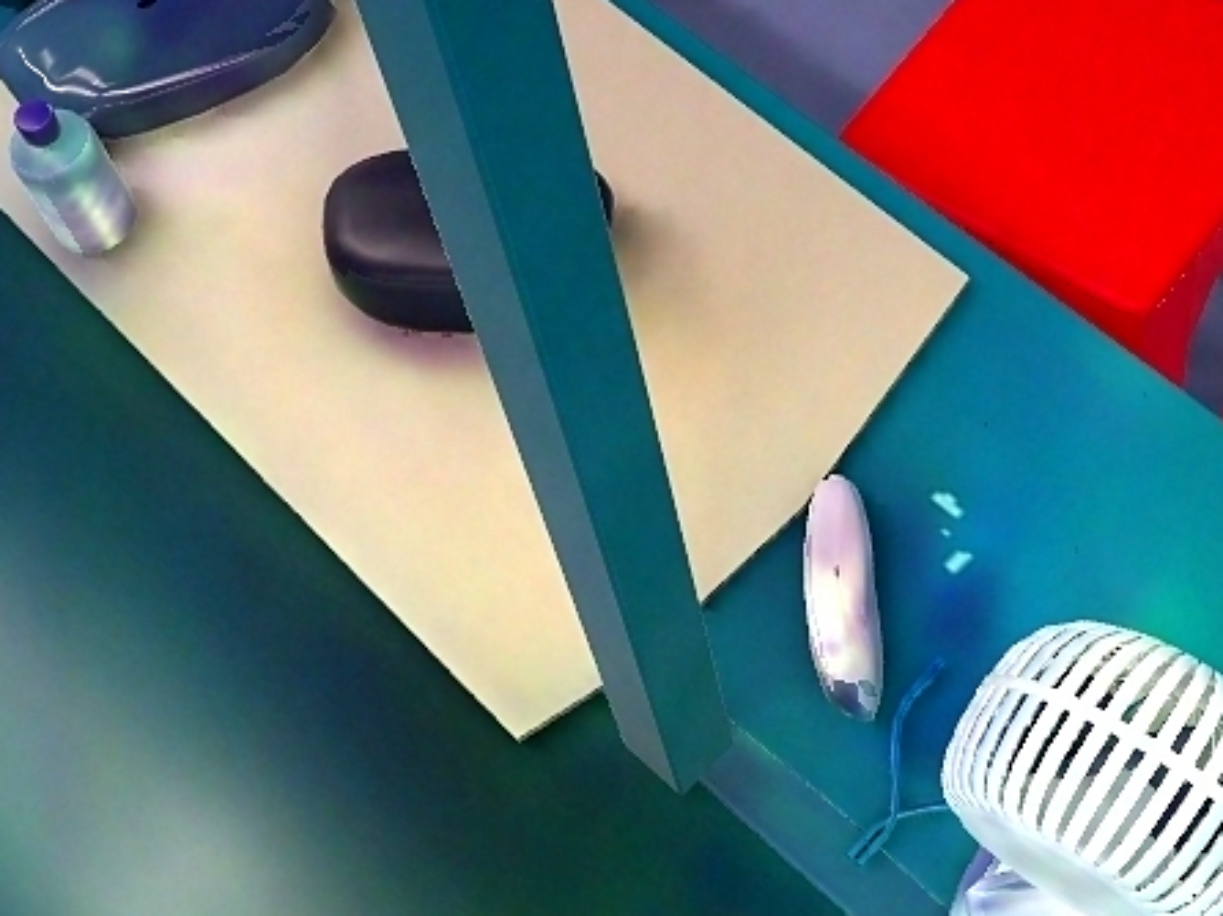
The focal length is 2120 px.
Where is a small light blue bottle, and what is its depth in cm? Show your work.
Pixel: (80, 163)
Edges: (25, 101), (112, 246)
Size in pixels = sqrt((112 - 25)^2 + (246 - 101)^2) = 169 px
Physical size: about 9.3 cm
Depth = focal length * physical size / size in pixels = 2120 * 9.3 / 169 = 116.7 cm
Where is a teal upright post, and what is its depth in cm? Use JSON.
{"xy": [511, 102], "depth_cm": 59.7}
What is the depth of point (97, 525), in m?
1.14
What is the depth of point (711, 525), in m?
1.10
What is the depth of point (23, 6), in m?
1.29
